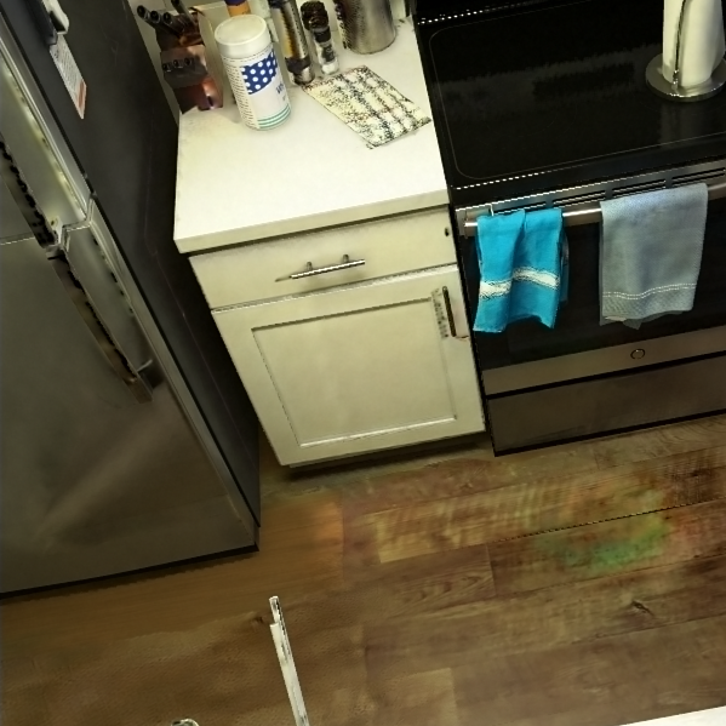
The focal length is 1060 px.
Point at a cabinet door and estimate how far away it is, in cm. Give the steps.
Location: (407, 386)
Edge pixels: (244, 386), (471, 347)
Apparent size = sqrt((471 - 244)**2 + (386 - 347)**2) = 230 px
Actual size ~ 52.9 cm
Depth = focal length * actual size / apparent size = 1060 * 52.9 / 230 = 243.8 cm
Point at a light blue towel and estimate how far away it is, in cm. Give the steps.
Location: (647, 262)
Edge pixels: (598, 256), (701, 256)
Apparent size = 701 - 598 = 103 px
Actual size ~ 21.1 cm
Depth = focal length * actual size / apparent size = 1060 * 21.1 / 103 = 217.1 cm
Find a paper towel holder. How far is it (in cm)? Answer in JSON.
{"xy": [703, 87], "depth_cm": 213.1}
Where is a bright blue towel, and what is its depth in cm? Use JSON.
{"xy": [513, 269], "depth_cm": 217.0}
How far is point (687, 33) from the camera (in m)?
2.049
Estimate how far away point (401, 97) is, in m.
2.251
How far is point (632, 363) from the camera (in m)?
2.541
